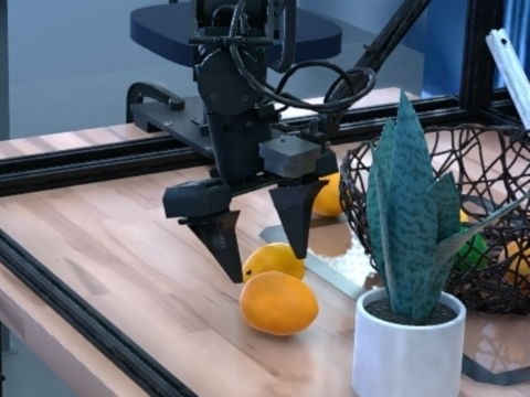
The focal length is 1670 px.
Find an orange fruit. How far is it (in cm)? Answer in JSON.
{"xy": [284, 302], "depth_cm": 152.9}
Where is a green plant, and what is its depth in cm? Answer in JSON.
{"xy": [420, 257], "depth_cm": 138.4}
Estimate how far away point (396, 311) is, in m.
1.428
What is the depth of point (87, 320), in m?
1.539
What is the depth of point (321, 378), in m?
1.478
